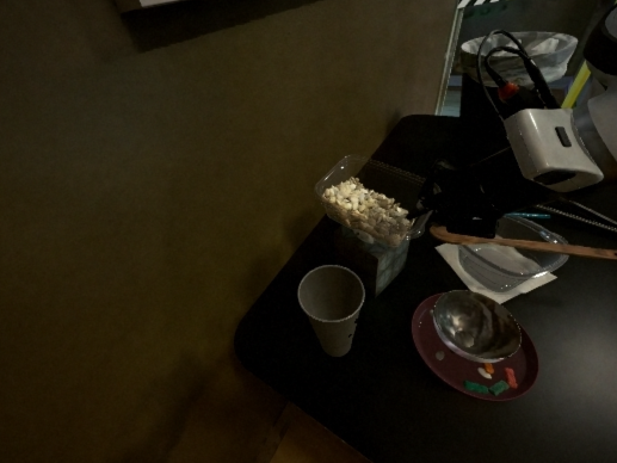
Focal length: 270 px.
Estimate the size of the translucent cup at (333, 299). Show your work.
Physical size: about 12.9 cm
Edges: (317, 267), (353, 336)
Apparent size = sqrt((353 - 317)^2 + (336 - 267)^2) = 78 px
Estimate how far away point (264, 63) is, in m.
0.434
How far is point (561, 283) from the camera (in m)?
0.535
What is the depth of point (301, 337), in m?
0.540
